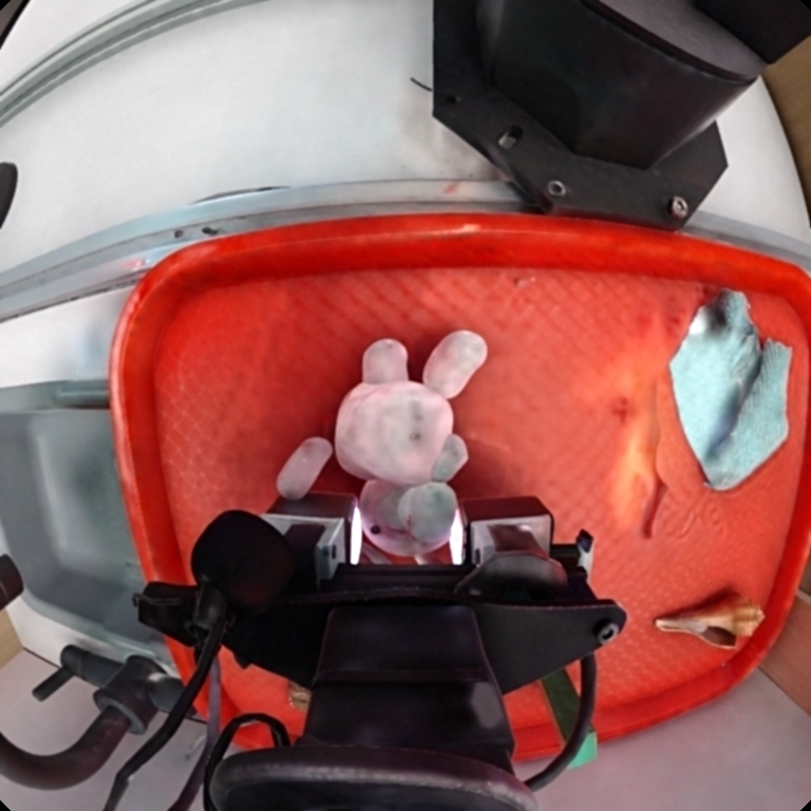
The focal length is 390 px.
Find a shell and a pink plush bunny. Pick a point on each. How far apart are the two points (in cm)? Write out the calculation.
Shell: at (743, 614), depth ≈ 14.5 cm
Pink plush bunny: at (379, 440), depth ≈ 11.4 cm
Gap across the image ≈ 23.7 cm
Depth gap = 14.5 - 11.4 = 3.1 cm
Distance = √(gap across the image² + depth gap²) = √(23.7² + 3.1²) = 23.9 cm
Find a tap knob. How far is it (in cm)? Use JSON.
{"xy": [71, 659], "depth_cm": 16.2}
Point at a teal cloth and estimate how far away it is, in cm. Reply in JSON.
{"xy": [714, 379], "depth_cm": 15.3}
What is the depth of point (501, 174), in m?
0.17
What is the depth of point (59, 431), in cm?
22.8
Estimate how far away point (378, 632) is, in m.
0.06
